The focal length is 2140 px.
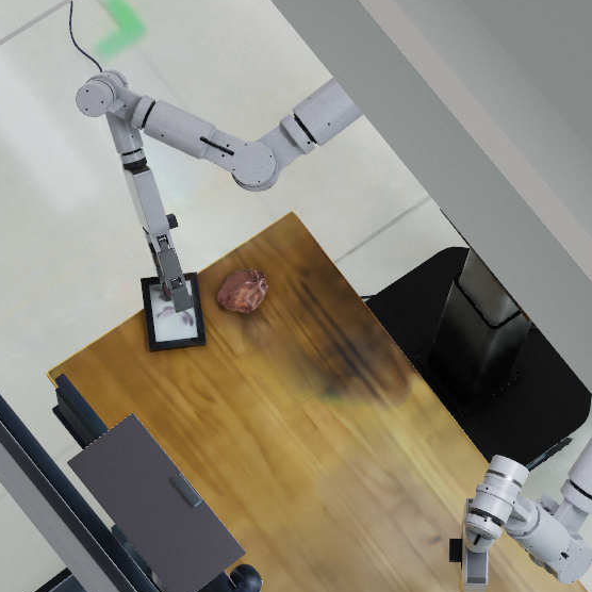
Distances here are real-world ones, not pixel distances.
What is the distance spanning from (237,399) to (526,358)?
0.854 metres

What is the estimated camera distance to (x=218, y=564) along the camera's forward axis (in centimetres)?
308.1

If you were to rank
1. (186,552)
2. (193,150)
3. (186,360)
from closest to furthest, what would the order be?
1. (186,552)
2. (193,150)
3. (186,360)

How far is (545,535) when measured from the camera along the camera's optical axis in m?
3.675

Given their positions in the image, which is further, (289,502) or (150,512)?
(289,502)

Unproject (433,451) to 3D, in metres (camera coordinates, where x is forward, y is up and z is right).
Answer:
(4.291, -0.313, 0.276)

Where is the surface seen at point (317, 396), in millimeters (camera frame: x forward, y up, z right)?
(4318, -203, 44)

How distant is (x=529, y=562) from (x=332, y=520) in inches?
15.66

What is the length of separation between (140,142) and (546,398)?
1.219 metres

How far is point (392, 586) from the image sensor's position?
419.4 centimetres

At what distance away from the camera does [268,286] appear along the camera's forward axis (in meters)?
4.393

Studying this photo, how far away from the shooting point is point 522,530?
11.942 feet

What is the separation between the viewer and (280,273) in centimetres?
440.4

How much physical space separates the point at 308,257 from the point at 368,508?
544mm

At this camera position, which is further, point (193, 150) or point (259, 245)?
point (259, 245)

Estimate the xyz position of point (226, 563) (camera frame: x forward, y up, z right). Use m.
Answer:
(3.082, -0.385, -0.100)

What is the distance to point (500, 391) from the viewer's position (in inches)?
190.46

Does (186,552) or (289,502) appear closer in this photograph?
(186,552)

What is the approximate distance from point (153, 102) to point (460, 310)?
79.8 cm

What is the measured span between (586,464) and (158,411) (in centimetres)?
93.1

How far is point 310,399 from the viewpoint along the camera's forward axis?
169.88 inches

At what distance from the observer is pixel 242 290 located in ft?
14.145

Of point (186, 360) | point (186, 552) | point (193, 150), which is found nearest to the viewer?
point (186, 552)
